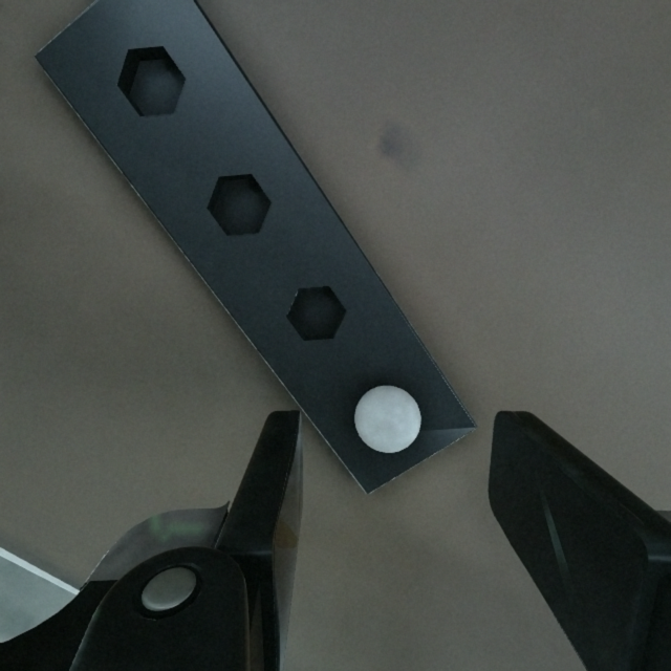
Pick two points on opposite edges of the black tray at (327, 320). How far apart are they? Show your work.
True span ≈ 4.4 cm
Edges: (202, 278), (321, 187)
Span in the image = √((321 − 202)² + (278 − 187)²) = 150 px
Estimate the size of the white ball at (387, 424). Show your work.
True span ≈ 1.9 cm
Edges: (387, 385), (387, 452)
Span in the image = 452 − 385 = 67 px
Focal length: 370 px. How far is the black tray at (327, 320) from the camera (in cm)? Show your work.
Depth = focal length × true span / span in the image = 370 × 4.4 / 150 = 10.9 cm
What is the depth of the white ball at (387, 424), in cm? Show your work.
Depth = focal length × true span / span in the image = 370 × 1.9 / 67 = 10.5 cm
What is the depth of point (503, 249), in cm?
11.8
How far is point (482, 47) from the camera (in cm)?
10.6
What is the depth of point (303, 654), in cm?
15.2
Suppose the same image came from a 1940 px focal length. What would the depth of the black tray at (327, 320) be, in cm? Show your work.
Depth = focal length × true span / span in the image = 1940 × 4.4 / 150 = 56.9 cm
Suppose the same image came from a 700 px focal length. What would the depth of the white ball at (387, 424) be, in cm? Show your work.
Depth = focal length × true span / span in the image = 700 × 1.9 / 67 = 19.9 cm
